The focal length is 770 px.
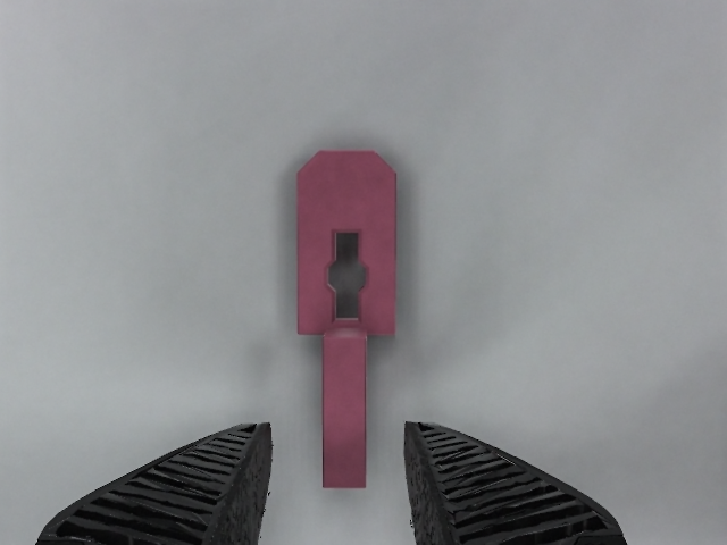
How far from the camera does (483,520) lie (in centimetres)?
11.8

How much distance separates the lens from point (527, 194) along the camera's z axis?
6.98 inches

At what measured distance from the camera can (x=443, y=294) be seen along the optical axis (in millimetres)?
179

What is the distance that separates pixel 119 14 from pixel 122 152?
1.23 inches

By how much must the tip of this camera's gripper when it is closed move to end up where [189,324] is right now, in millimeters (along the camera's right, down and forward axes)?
(-35, -23, 17)

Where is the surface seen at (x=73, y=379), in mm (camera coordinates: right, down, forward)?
(-68, 25, 181)

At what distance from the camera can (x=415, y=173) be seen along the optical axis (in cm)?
17.7

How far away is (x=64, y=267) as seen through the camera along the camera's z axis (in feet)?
0.588

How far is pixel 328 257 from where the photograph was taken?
172 millimetres

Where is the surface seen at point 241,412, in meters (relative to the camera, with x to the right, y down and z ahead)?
(-0.029, 0.033, 0.181)

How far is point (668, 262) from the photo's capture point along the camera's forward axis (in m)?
0.178

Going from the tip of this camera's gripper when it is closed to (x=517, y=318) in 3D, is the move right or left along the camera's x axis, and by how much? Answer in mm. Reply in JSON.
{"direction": "right", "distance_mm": 41}

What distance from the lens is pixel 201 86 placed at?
0.579ft

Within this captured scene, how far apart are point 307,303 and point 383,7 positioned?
69 mm

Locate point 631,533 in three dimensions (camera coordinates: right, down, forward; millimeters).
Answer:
(63, 61, 182)

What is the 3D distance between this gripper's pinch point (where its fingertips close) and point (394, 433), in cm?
2.2

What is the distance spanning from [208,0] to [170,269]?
62mm

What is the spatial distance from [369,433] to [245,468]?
0.053m

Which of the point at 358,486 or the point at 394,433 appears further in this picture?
the point at 394,433

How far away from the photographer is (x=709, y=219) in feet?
0.582

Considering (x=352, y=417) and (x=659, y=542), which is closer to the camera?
(x=352, y=417)

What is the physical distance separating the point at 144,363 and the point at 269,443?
0.132ft

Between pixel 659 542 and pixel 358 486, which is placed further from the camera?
pixel 659 542

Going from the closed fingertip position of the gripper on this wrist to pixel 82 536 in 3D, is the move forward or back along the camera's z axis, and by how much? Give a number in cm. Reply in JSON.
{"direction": "back", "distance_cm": 5.0}

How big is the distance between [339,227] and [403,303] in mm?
24
